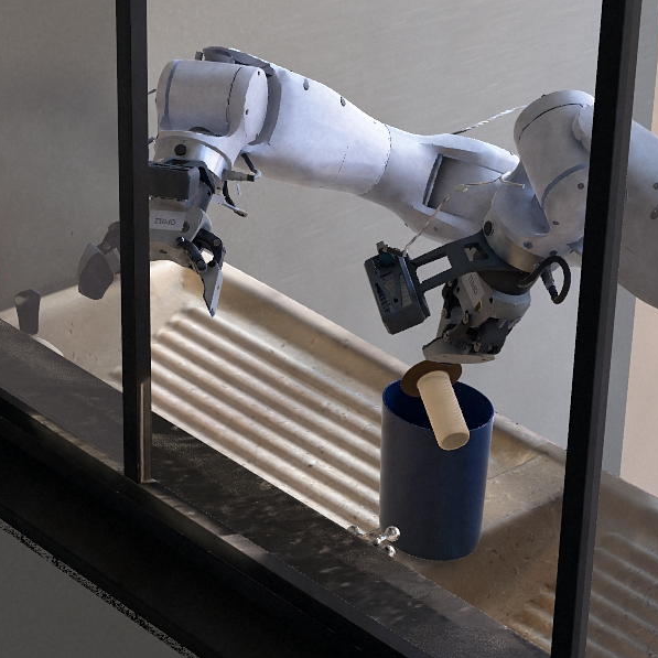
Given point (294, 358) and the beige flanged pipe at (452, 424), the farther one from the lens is point (294, 358).
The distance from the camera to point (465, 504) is 226 cm.
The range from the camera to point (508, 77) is 319 cm.
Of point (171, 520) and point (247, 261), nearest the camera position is point (171, 520).
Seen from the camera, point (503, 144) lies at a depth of 323 cm.
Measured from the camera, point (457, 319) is 215 cm away.
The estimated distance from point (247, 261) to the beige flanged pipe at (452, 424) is 89 cm.
